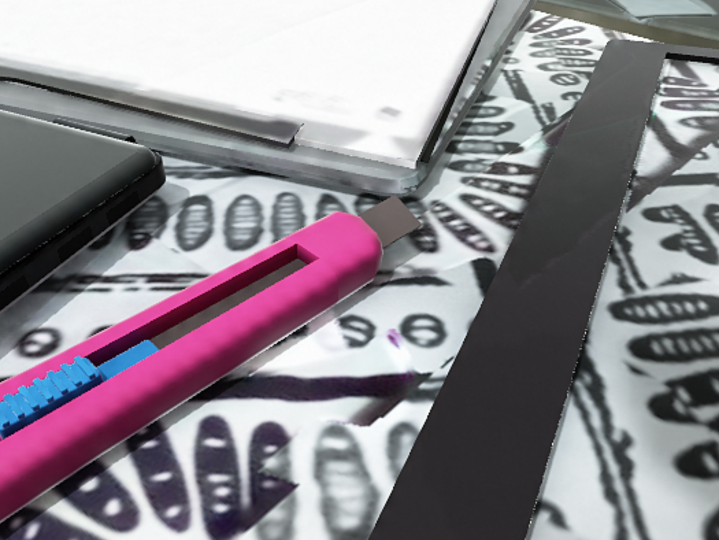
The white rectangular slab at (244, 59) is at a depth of 30.2 cm.
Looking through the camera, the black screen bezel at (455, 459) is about 15.3 cm away.
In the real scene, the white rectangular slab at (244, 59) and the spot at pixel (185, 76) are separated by 2.7 cm, point to point.
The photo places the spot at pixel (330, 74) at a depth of 28.8 cm.
